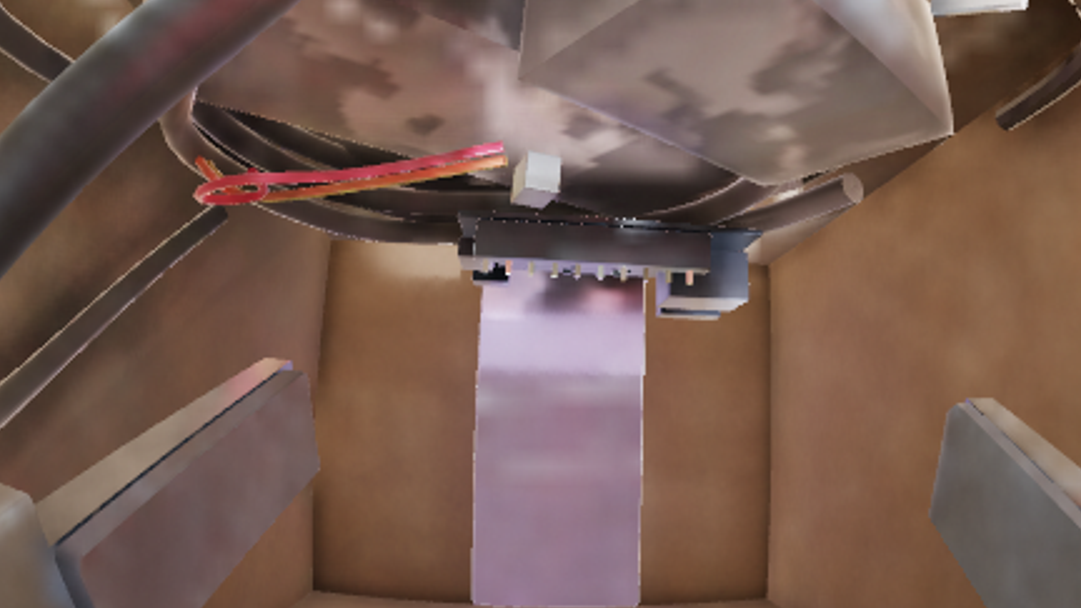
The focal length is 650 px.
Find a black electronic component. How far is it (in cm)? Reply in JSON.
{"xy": [579, 246], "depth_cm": 14.0}
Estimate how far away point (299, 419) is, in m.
0.07
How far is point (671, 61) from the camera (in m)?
0.08
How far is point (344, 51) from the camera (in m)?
0.09
